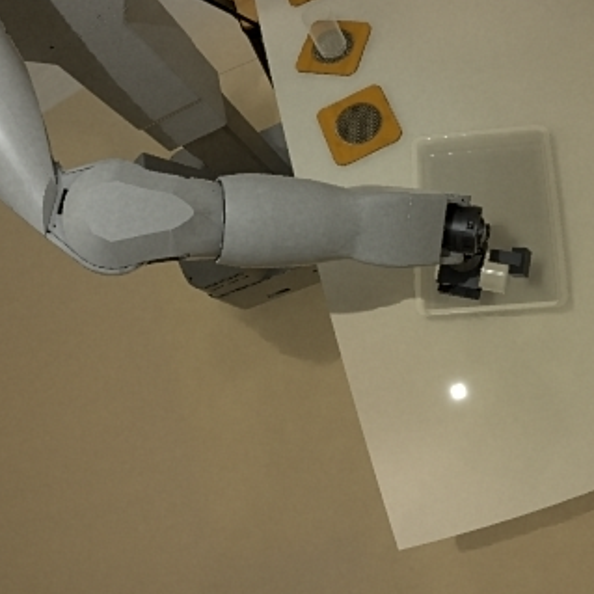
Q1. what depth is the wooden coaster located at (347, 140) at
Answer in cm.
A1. 108.0

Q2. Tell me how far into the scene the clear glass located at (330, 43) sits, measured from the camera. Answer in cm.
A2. 109.0

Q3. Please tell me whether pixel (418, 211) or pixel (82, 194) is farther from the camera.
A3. pixel (418, 211)

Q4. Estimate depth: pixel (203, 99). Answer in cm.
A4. 110.4

